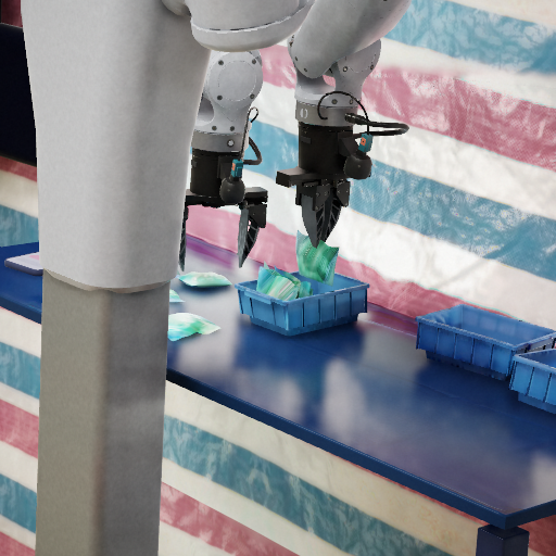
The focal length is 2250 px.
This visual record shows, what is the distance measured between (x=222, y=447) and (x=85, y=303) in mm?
788

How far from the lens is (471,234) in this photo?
2832 mm

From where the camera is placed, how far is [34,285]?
9.590 feet

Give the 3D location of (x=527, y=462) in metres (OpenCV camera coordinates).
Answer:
(0.263, 0.194, 2.381)

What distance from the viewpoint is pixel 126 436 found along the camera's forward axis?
99.42 inches

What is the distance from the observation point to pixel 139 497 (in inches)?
100.84

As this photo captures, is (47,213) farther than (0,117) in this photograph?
No

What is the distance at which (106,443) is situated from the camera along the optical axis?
250.9 centimetres

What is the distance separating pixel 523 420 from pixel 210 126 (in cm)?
61.6

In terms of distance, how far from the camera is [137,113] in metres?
2.382

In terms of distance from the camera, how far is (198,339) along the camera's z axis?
273.5 cm

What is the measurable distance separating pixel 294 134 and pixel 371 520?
532 millimetres

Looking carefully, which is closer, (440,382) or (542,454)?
(542,454)

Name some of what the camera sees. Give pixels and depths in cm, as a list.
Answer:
- green bag (203, 280): 294.6 cm
- blue bin (455, 338): 266.9 cm

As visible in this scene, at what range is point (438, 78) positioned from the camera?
2.869 m

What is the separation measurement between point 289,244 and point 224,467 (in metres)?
0.372

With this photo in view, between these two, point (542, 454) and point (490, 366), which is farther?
point (490, 366)

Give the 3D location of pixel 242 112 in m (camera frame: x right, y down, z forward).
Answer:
(-0.045, -0.211, 2.865)
